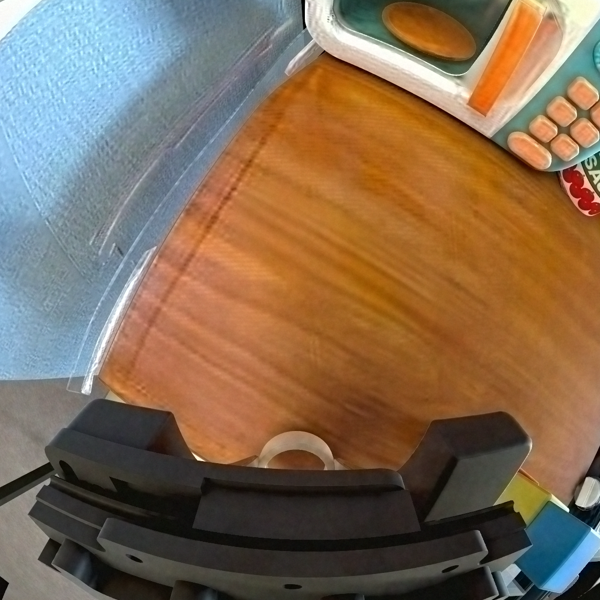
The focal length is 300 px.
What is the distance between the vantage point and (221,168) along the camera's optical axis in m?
0.177

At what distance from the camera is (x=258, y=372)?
16.9 centimetres

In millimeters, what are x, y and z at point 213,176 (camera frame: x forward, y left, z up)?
(177, 56, 79)

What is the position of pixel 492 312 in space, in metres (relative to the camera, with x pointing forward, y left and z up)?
(0.171, -0.127, -0.009)

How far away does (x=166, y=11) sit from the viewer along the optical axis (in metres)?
0.167

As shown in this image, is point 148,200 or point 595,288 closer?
point 595,288

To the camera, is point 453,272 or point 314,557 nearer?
point 314,557

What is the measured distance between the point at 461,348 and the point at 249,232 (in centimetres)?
15.0

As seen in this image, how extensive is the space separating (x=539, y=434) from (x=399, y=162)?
23.0 centimetres

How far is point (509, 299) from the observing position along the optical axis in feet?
0.563

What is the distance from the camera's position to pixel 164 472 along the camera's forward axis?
0.035m

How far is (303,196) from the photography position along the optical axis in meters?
0.176

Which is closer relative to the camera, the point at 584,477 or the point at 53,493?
the point at 53,493

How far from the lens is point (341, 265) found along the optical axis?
0.173 metres

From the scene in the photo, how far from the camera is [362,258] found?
0.173 m

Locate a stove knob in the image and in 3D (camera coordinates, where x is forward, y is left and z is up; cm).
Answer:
(580, 483), at (15.4, -26.3, -17.5)

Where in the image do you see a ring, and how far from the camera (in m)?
[281,446], 0.137 m

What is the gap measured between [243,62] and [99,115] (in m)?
0.200

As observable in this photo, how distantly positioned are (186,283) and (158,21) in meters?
0.259

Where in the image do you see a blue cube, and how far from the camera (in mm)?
(540, 528), 69 mm
